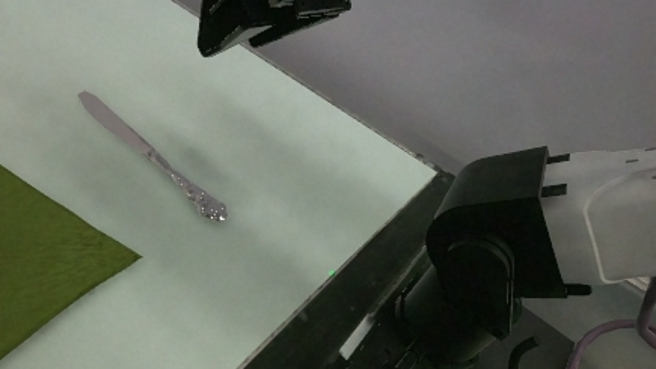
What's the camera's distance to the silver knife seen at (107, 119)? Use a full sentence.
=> The scene depth at the silver knife seen at (107, 119) is 39.2 cm.
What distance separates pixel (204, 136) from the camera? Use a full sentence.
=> From the viewpoint of this photo, pixel (204, 136) is 42.6 cm away.
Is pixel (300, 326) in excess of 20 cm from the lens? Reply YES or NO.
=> YES
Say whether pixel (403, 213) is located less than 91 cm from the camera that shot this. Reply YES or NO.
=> YES
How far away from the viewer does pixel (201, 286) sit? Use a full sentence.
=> The distance from the camera to pixel (201, 286) is 29.4 cm.
